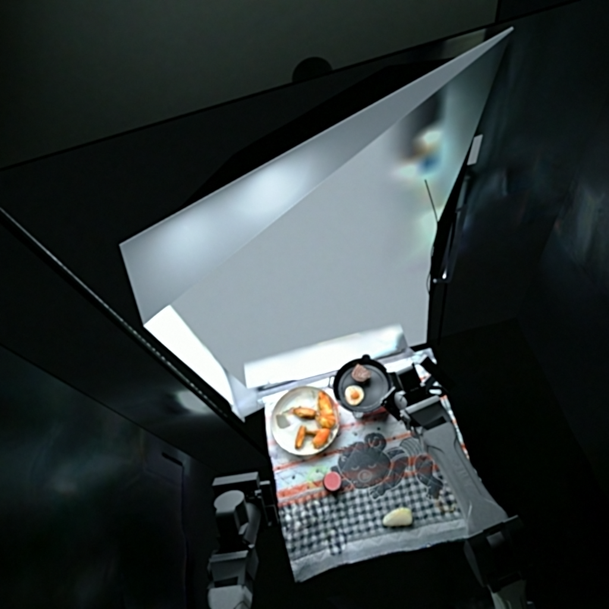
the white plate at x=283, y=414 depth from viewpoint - 134 cm.
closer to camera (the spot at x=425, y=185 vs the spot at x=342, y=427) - The spot at x=425, y=185.
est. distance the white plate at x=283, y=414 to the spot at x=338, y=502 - 28 cm.
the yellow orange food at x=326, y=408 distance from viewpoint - 130 cm.
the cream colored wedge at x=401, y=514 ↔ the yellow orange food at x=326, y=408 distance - 32 cm.
